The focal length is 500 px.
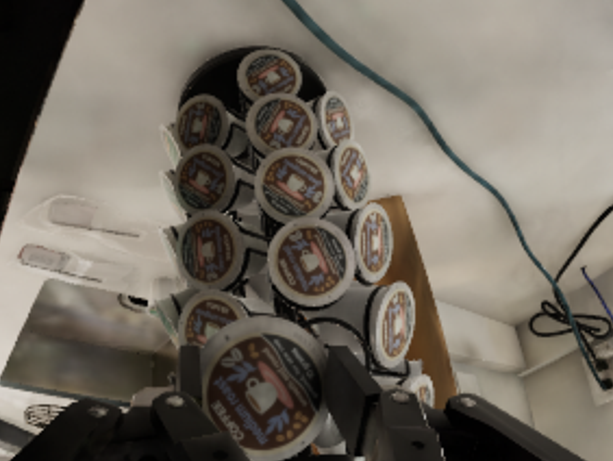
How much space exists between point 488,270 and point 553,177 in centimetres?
22.9

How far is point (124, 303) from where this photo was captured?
41.57 inches

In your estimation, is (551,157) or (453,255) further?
(453,255)

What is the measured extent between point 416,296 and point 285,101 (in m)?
0.28

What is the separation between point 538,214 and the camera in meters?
0.70

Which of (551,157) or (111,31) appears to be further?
(551,157)

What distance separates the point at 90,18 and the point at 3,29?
41.65 inches

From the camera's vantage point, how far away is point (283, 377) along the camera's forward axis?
0.531 ft

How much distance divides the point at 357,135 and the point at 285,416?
1.331 feet

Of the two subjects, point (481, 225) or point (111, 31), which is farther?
point (481, 225)

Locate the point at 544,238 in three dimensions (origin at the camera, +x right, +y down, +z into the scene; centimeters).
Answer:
(39.7, 0.7, 76.5)

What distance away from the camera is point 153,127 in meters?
0.47

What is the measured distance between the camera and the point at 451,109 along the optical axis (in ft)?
1.69

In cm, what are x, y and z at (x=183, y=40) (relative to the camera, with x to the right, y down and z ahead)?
(-9.8, -16.4, 39.5)

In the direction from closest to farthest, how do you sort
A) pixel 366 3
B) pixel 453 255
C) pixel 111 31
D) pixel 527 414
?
pixel 111 31
pixel 366 3
pixel 453 255
pixel 527 414

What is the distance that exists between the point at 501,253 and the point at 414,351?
361 millimetres

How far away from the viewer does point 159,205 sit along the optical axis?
1.833ft

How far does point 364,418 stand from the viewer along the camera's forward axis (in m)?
0.13

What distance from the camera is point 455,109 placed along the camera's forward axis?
1.694 feet

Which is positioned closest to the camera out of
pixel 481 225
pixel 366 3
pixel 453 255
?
pixel 366 3

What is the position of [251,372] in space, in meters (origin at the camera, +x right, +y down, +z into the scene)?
(-0.017, 0.047, 0.159)

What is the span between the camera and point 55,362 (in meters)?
1.08

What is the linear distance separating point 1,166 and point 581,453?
1.89 m
